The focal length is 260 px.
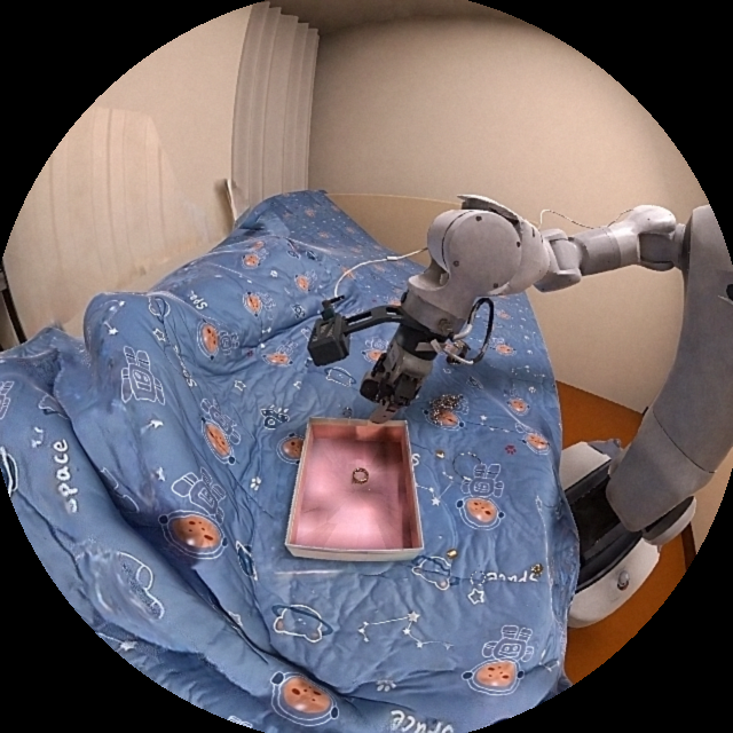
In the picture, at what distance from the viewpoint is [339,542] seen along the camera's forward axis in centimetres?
27.6

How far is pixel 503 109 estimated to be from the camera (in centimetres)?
88.5

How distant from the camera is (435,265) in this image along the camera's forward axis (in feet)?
0.944

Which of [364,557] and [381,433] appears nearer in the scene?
[364,557]

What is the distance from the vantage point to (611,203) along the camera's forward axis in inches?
34.27

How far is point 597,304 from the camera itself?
4.053 ft

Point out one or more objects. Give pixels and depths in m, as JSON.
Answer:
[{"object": "open box", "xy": [346, 514], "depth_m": 0.310}]

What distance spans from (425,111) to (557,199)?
1.013m

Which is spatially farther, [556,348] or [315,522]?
[556,348]

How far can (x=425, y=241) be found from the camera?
156.0 centimetres

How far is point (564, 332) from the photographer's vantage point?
4.770 feet

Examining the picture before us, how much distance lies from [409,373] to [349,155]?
197.0 centimetres

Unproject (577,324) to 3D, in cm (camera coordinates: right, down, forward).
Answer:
(145.2, -28.7, 137.5)

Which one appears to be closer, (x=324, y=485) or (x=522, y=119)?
(x=324, y=485)

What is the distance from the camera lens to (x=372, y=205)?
5.170ft

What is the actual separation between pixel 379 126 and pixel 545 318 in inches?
69.60

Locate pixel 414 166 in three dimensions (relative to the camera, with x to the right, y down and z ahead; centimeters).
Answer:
(31.5, -132.6, 136.6)

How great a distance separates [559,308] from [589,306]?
0.231 metres
